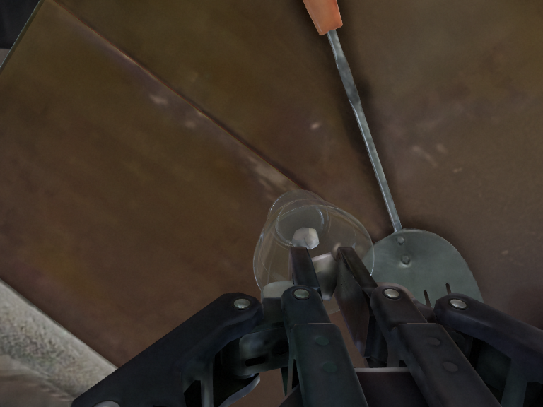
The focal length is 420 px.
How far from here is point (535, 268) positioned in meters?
0.261

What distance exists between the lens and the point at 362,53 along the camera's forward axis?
0.219m

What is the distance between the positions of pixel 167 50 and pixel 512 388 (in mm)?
201

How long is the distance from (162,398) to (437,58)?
0.212 metres

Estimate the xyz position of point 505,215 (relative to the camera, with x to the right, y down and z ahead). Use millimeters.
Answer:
(141, 7, 249)

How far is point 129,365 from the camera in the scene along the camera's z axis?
92 millimetres

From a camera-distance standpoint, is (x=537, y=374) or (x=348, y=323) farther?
(x=348, y=323)

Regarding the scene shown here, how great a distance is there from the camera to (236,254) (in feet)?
0.810

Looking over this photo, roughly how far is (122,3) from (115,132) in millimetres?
64

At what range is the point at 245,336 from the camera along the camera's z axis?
0.381 ft

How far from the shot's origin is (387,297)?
0.413ft

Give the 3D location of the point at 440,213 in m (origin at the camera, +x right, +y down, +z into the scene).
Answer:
(0.100, 0.006, 0.247)

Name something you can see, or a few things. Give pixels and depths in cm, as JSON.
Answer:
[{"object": "slotted spatula", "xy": [418, 268], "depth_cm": 24.0}]

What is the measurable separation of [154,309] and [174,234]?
0.051 m

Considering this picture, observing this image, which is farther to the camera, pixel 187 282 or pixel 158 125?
pixel 187 282

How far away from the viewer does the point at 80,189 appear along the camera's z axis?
0.231 meters

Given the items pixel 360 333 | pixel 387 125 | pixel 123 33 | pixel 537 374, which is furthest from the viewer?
pixel 387 125

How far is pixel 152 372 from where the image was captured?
0.297 feet
